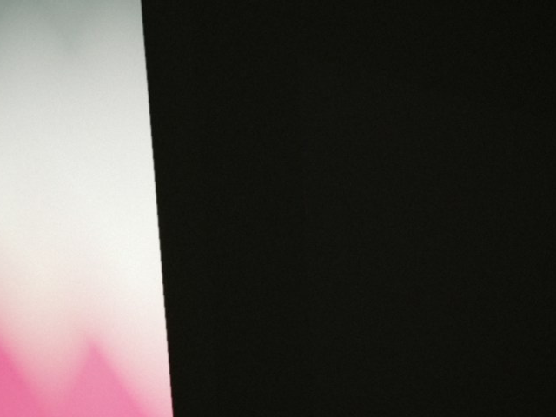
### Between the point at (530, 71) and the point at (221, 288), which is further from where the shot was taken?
The point at (221, 288).

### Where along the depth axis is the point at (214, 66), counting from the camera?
~3.48 m.

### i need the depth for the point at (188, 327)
~3.74 m.

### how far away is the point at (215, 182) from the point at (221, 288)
~0.18 m.

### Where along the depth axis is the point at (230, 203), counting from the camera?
~3.57 m.

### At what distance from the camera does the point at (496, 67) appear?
~3.13 m.

